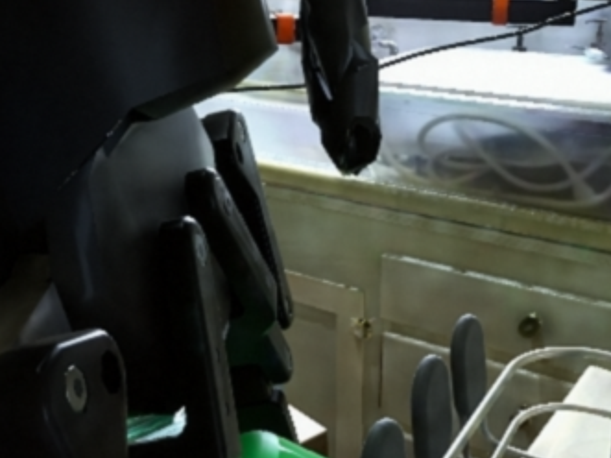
> depth of the point at [488, 183]
Reply in plain English.
Maybe 1.131 m.
> Please tell me the depth of the point at [514, 168] as seen from the camera. Reply in plain English.
Looks like 1.089 m.
> The point at [501, 10] closer than the flat box at [569, 109]?
yes
> From where this photo was taken, how far away is the point at [183, 447]? Reply in plain English.
Maybe 0.135 m.
